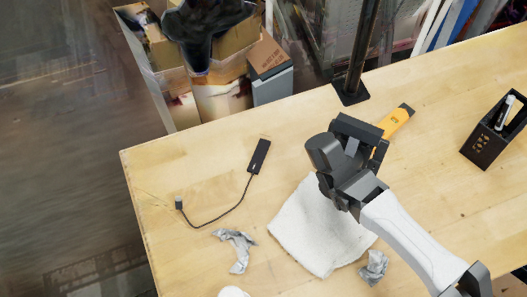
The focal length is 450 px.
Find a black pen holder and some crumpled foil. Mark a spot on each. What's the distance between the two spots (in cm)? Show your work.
Black pen holder: at (497, 144), depth ≈ 99.3 cm
Crumpled foil: at (377, 257), depth ≈ 96.8 cm
Gap in the image plane ≈ 36.0 cm
Depth gap = 99.3 − 96.8 = 2.5 cm
Distance = √(gap in the image plane² + depth gap²) = √(36.0² + 2.5²) = 36.1 cm
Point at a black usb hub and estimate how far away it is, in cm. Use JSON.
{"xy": [264, 145], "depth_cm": 108.6}
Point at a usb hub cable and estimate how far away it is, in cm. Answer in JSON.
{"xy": [177, 205], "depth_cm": 99.2}
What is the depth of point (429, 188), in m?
1.065
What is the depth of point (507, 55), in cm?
125.5
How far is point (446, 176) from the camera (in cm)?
108.0
